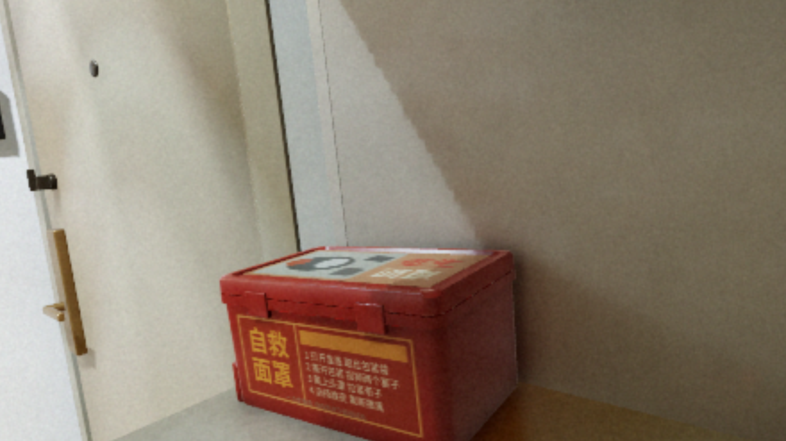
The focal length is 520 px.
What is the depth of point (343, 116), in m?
0.49
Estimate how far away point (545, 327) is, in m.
0.38
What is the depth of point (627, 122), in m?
0.32
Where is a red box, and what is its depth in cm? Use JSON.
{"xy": [420, 331], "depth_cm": 29.9}
